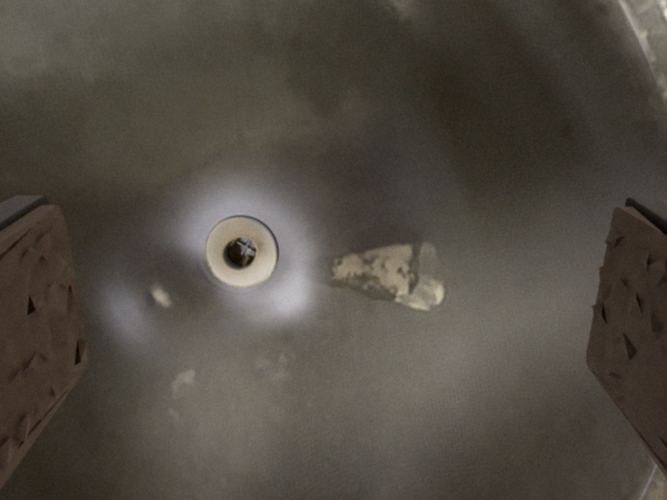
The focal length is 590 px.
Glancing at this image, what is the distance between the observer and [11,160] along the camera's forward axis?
0.401m

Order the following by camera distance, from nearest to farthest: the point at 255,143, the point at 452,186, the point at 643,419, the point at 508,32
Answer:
the point at 643,419, the point at 508,32, the point at 452,186, the point at 255,143

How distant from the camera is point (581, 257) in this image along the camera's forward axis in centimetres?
33.5

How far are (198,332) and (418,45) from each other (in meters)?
0.272

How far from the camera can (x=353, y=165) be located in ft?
1.415

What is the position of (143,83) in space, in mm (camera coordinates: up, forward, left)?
(114, 406, 130)

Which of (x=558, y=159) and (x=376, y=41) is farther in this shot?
(x=376, y=41)

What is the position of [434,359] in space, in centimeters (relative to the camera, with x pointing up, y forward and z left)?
(-7.9, 42.0, -7.3)

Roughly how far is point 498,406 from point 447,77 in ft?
0.692

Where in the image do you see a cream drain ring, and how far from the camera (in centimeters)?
(237, 256), 48.6 centimeters

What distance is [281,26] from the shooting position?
38.0cm

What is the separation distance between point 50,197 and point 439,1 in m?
0.297

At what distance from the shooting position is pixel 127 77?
402 mm

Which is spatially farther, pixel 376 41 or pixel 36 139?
pixel 36 139

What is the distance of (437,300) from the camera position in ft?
1.382

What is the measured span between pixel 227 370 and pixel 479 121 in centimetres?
26.9

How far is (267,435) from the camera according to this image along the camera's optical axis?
0.451 metres

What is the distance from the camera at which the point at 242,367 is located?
0.468 meters
